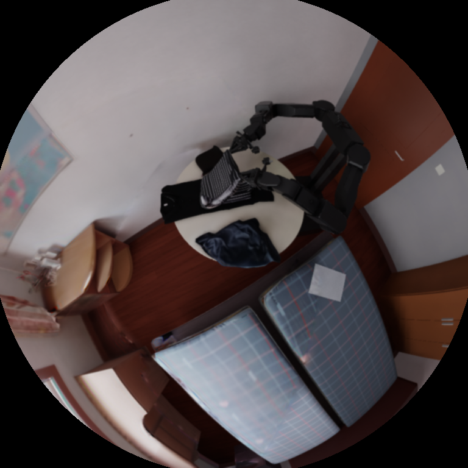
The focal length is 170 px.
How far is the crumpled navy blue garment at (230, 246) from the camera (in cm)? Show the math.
Actual size ≈ 35.0 cm
Edge pixels: (204, 252), (269, 239)
Size in the image = √((269 − 204)² + (252 − 239)²) = 66 px
Distance from the camera = focal length × actual size ÷ size in the image = 170 × 35.0 ÷ 66 = 90.2 cm
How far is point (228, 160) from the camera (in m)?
0.723
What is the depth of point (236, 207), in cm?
93.0
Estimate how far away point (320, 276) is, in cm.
103.2
